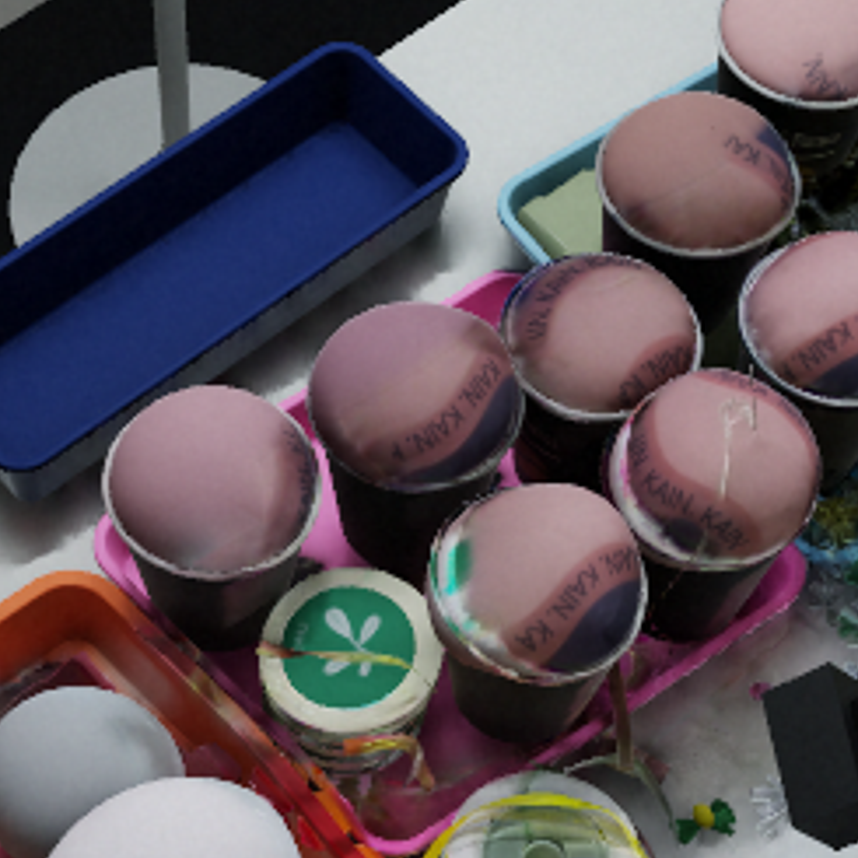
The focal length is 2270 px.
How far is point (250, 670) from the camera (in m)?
0.894
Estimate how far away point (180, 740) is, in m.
0.881
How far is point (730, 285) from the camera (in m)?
0.908
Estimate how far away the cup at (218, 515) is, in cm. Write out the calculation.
Physical size ≈ 7.5 cm
Opposite edges: (133, 556), (318, 468)
Size in pixels = √((318 - 133)² + (556 - 468)²) = 205 px
Depth = focal length × physical size / size in pixels = 2270 × 7.5 / 205 = 83.0 cm
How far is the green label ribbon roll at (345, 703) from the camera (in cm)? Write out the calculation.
Physical size ≈ 8.1 cm
Opposite edges: (340, 777), (356, 567)
Size in pixels = √((356 - 340)² + (777 - 567)²) = 211 px
Depth = focal length × physical size / size in pixels = 2270 × 8.1 / 211 = 87.1 cm
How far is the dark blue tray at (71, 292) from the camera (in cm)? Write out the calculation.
Physical size ≈ 9.0 cm
Opposite edges: (128, 175), (251, 350)
Size in pixels = √((251 - 128)² + (350 - 175)²) = 214 px
Depth = focal length × physical size / size in pixels = 2270 × 9.0 / 214 = 95.5 cm
